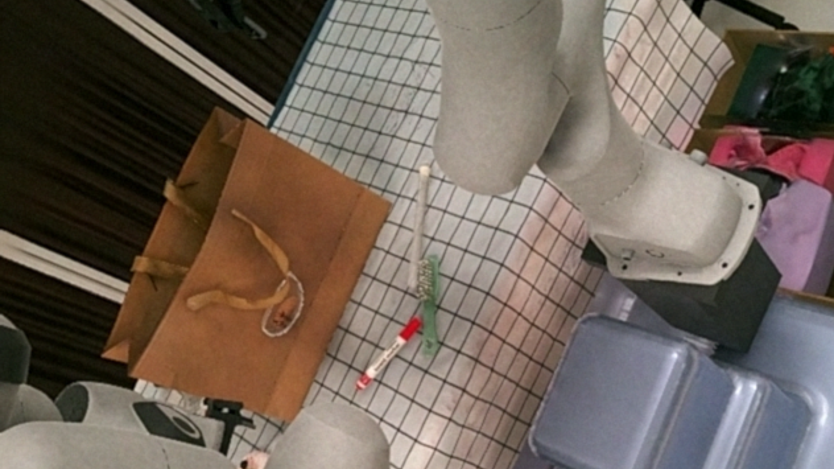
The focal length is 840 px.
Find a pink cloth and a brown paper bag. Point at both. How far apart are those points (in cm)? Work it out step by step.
Pink cloth: pixel (799, 161), depth ≈ 145.4 cm
Brown paper bag: pixel (235, 172), depth ≈ 116.8 cm
Gap across the image ≈ 88.6 cm
Depth gap = 145.4 - 116.8 = 28.6 cm
Distance = sqrt(gap across the image^2 + depth gap^2) = sqrt(88.6^2 + 28.6^2) = 93.1 cm
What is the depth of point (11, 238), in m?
1.57
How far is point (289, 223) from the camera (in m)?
1.25
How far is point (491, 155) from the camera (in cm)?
79.2
